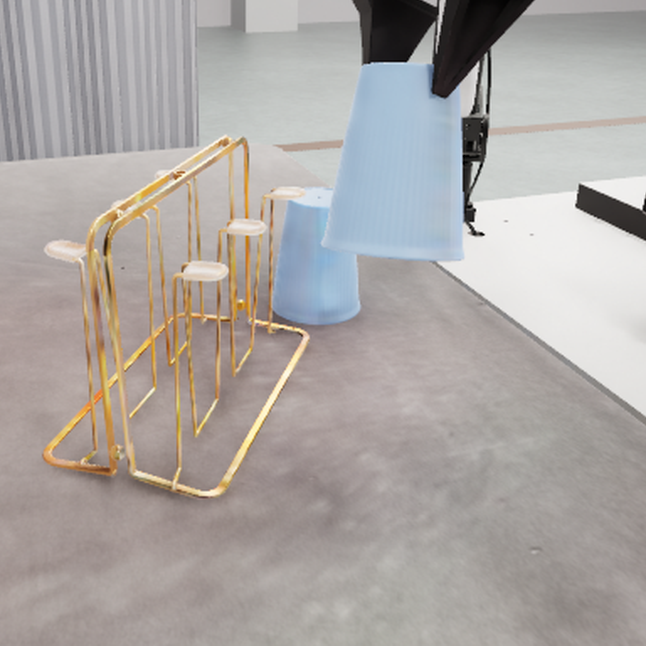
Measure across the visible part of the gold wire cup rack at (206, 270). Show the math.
Real size ≈ 21.3 cm
Edge pixels: (175, 492), (177, 166)
Size in the image = √((177 − 175)² + (492 − 166)²) = 326 px
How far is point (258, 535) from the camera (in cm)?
45.7
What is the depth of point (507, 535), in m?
0.46
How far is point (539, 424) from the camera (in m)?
0.56
